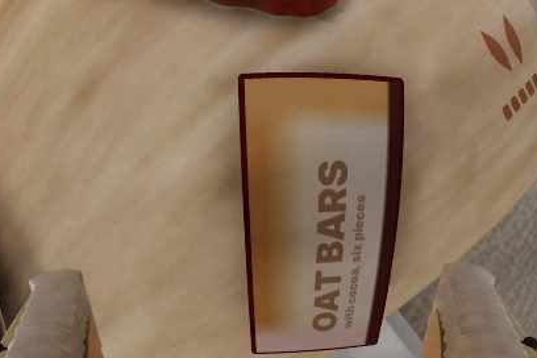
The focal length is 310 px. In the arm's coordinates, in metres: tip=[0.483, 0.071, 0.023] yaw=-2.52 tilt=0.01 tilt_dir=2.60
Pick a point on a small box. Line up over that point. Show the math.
Small box: at (333, 299)
Going straight down, the gripper lands at: (261, 263)
Offset right in the picture ≈ 0.030 m
Offset up in the picture ≈ -0.017 m
Picture right, in the arm's axes = (cos(yaw), sin(yaw)) = (cos(-2.52), sin(-2.52)) = (-0.813, -0.582)
Picture up, in the arm's axes = (-sin(yaw), cos(yaw)) = (0.582, -0.813)
Move = offset right × picture right + offset up × picture up = 0.030 × (-0.813, -0.582) + (-0.017) × (0.582, -0.813) = (-0.034, -0.004) m
Target = tip + move = (0.483, 0.071) + (-0.034, -0.004) = (0.449, 0.067) m
Length of the move = √((-0.034)² + (-0.004)²) = 0.034 m
Lined up before moving (within 0.02 m)? 0.034 ≥ 0.02, so no
